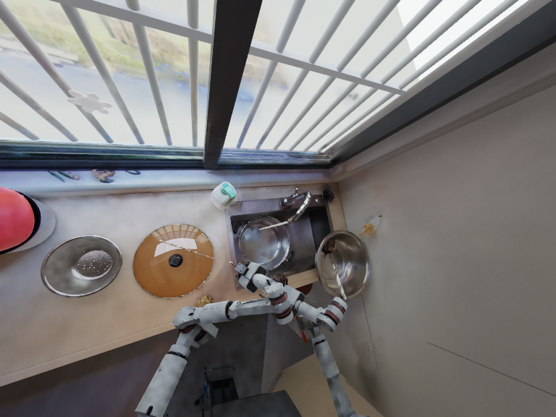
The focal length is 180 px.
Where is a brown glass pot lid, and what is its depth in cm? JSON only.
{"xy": [162, 266], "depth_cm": 74.7}
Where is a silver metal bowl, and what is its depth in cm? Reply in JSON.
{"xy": [82, 264], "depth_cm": 68.3}
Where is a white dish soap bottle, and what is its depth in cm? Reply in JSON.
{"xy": [225, 195], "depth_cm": 74.2}
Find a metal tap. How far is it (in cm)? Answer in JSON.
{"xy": [284, 204], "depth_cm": 103.7}
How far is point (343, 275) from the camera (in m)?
1.144
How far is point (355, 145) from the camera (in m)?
0.957
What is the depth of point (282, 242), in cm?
119.9
